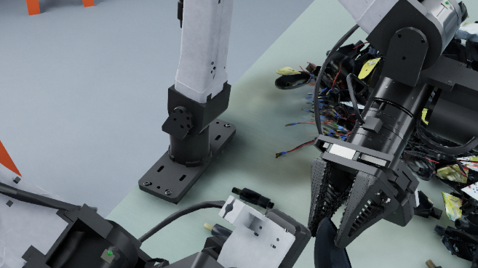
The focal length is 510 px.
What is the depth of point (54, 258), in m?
0.347
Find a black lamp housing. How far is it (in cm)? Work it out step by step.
Pixel: (451, 235)
Endpoints: (450, 252), (458, 229)
Span in the image = √((458 - 450)² + (252 - 229)²) = 24 px
Physical span ≈ 3.6 cm
Depth = focal length · physical span / span in the image = 510 · 3.6 / 24 = 76.5 cm
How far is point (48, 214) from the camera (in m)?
0.339
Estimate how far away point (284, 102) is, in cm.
96.8
